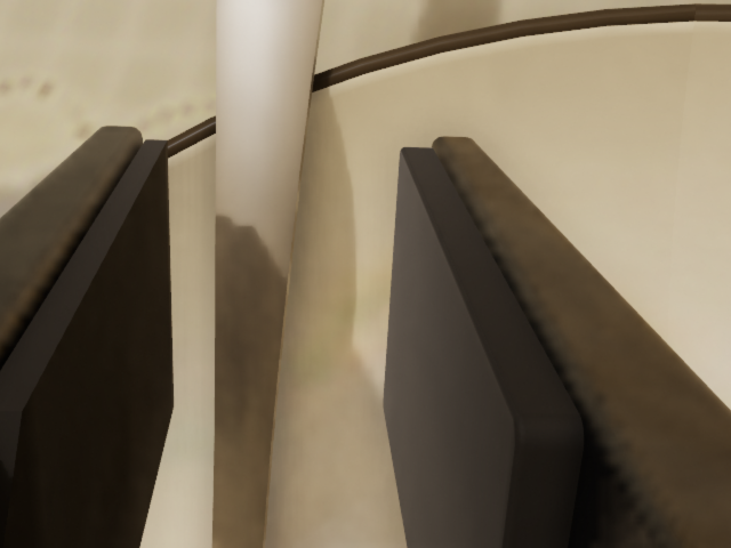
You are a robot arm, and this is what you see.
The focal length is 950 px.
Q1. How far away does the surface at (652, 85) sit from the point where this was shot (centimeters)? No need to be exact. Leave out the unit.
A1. 10

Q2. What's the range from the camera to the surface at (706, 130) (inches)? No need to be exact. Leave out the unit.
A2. 4

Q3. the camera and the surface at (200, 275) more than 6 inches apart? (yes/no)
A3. no

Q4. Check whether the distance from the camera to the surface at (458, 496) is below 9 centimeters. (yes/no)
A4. yes

